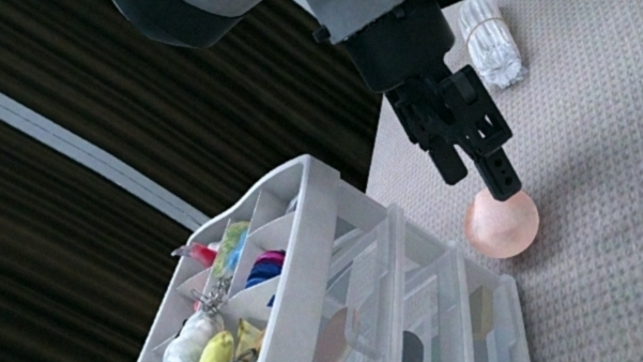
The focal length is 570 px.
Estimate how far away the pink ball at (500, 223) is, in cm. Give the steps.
Actual size ≈ 6.0 cm
Endpoints: (464, 221), (537, 225)
Size in the image = √((537 − 464)² + (225 − 221)²) = 73 px
Distance = focal length × actual size / size in the image = 570 × 6.0 / 73 = 46.8 cm
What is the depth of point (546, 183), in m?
0.512
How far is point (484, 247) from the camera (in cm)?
47.5
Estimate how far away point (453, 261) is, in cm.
44.8
